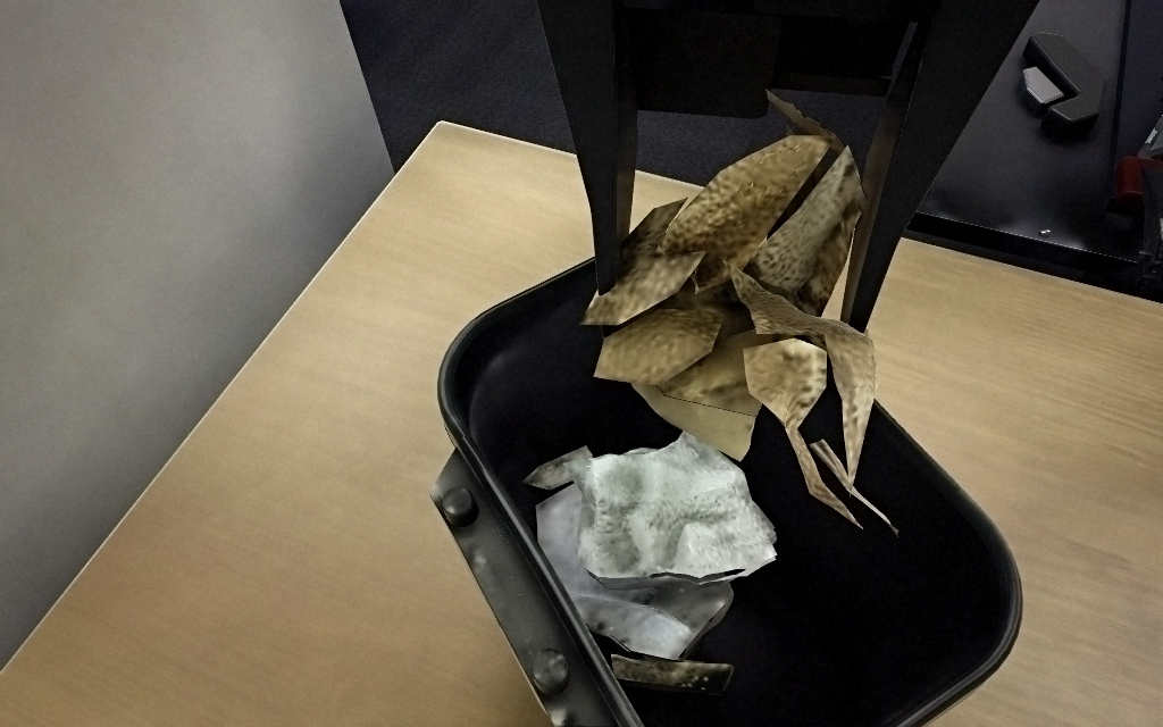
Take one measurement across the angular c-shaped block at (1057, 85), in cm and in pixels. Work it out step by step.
Physical span ≈ 5.9 cm
Edges: (1033, 110), (1086, 57)
Span in pixels = sqrt((1086 - 1033)^2 + (110 - 57)^2) = 75 px
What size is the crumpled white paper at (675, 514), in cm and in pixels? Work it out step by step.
Physical span ≈ 6.6 cm
Edges: (578, 541), (750, 495)
Span in pixels = sqrt((750 - 578)^2 + (541 - 495)^2) = 178 px
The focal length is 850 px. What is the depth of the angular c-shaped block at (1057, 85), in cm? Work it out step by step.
Distance = focal length * physical span / span in pixels = 850 * 5.9 / 75 = 66.9 cm
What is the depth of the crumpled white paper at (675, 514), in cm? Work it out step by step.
Distance = focal length * physical span / span in pixels = 850 * 6.6 / 178 = 31.5 cm
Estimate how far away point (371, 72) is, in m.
1.950
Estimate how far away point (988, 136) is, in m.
0.639
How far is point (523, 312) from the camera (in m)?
0.320
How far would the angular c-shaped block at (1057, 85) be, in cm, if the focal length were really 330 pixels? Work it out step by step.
Distance = focal length * physical span / span in pixels = 330 * 5.9 / 75 = 26.0 cm
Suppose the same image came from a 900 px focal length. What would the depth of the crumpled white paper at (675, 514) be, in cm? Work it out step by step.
Distance = focal length * physical span / span in pixels = 900 * 6.6 / 178 = 33.4 cm
